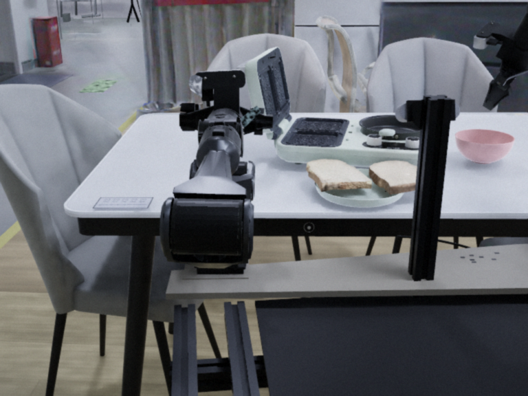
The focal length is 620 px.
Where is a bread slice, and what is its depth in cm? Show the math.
Position in the image: (344, 174)
Edges: (308, 176), (362, 173)
Size in pixels = √((362 − 308)² + (176 − 173)²) = 54 px
True size ≈ 11.0 cm
Distance from the camera = focal length × true size ÷ size in pixels = 620 × 11.0 ÷ 54 = 126.3 cm
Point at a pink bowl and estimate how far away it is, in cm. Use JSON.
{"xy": [474, 141], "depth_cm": 149.5}
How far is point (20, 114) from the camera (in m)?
1.59
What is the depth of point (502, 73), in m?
1.25
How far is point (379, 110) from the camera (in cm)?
224.1
